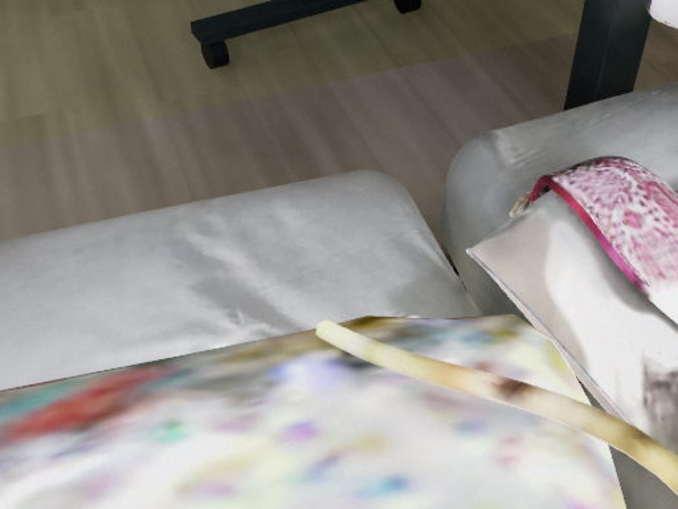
Need the farther of the spot at (585, 253) and the spot at (525, 40) from the camera. Answer: the spot at (525, 40)
Camera distance of the spot at (621, 208), in cm? Answer: 69.6 cm
how far away is the spot at (379, 467) from the camera in this shot
[cm] Answer: 25.4 cm
Can you tell how far the spot at (65, 61) is from the camera, in cm? Answer: 207.6 cm
